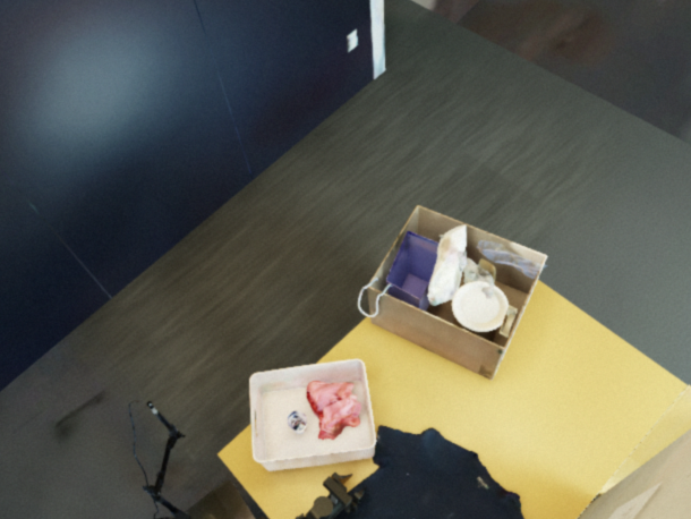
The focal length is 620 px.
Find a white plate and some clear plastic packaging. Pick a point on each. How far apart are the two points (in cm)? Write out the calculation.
White plate: pixel (492, 316), depth ≈ 200.3 cm
Clear plastic packaging: pixel (530, 270), depth ≈ 203.6 cm
Difference in the image plane ≈ 20.1 cm
Depth difference = 203.6 - 200.3 = 3.3 cm
Straight-line distance = sqrt(difference in the image plane^2 + depth difference^2) = sqrt(20.1^2 + 3.3^2) = 20.4 cm
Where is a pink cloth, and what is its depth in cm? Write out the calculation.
Location: (327, 401)
Edges: (328, 383), (342, 430)
Apparent span = sqrt((342 - 328)^2 + (430 - 383)^2) = 49 px
Actual span ≈ 16.1 cm
Distance = focal length * actual span / apparent span = 620 * 16.1 / 49 = 203.7 cm
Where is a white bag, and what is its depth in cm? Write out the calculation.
Location: (438, 289)
Edges: (440, 303), (456, 226)
Apparent span = sqrt((456 - 440)^2 + (303 - 226)^2) = 79 px
Actual span ≈ 27.0 cm
Distance = focal length * actual span / apparent span = 620 * 27.0 / 79 = 211.9 cm
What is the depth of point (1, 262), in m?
2.701
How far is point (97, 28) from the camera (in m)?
2.400
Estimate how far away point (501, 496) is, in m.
1.895
